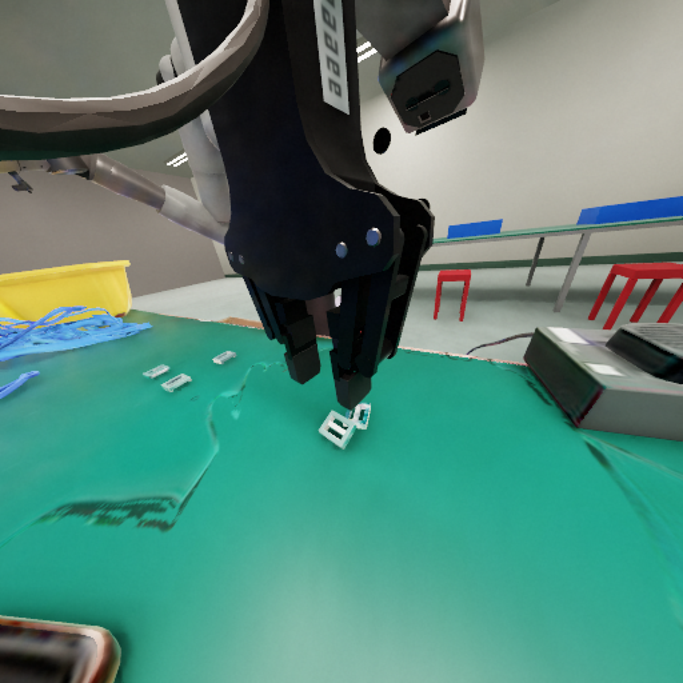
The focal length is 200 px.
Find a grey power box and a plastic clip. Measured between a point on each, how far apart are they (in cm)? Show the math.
Grey power box: pixel (592, 375), depth ≈ 10.8 cm
Plastic clip: pixel (352, 428), depth ≈ 12.1 cm
Offset across the image ≈ 13.4 cm
Depth offset = 12.1 − 10.8 = 1.3 cm
Straight-line distance = √(offset across the image² + depth offset²) = √(13.4² + 1.3²) = 13.5 cm
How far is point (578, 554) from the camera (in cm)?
7.3
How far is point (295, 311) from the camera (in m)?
0.099
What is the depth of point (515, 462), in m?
0.103
